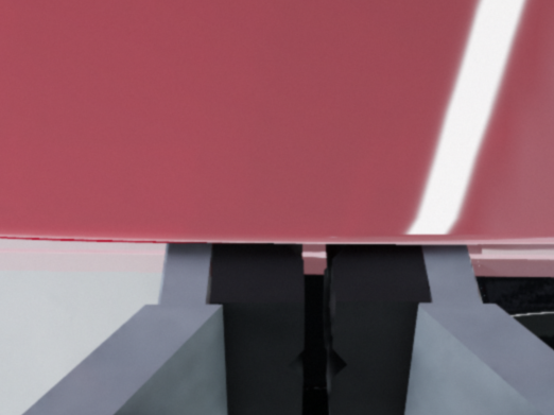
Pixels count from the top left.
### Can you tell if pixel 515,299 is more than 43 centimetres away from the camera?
No.

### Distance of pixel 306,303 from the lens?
Along the camera's viewing axis, pixel 306,303 is 22.9 centimetres out.

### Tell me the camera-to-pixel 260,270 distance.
Measured from the camera, pixel 260,270 is 9.6 centimetres away.

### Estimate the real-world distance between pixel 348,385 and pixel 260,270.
The vector from pixel 348,385 to pixel 260,270 has a length of 1.6 centimetres.

